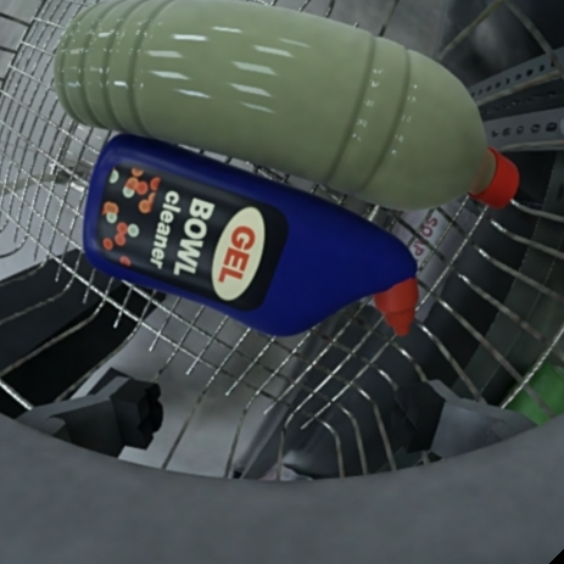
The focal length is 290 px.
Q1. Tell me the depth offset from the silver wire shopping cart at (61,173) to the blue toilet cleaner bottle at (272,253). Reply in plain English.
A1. I'd say -35 cm.

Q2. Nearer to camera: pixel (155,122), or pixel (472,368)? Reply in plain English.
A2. Pixel (155,122) sits closer.

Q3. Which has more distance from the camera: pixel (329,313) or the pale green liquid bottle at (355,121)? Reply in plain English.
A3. pixel (329,313)

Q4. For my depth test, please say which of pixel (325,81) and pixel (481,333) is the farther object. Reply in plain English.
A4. Pixel (481,333) is further away.

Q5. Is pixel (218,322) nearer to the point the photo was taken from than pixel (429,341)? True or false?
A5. false

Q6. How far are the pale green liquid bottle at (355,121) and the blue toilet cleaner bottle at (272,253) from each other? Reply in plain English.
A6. 7 cm

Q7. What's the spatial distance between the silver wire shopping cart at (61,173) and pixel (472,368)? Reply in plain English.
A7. About 78 cm, straight-line.

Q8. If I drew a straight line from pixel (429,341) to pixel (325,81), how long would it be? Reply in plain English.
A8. 61 cm or so.

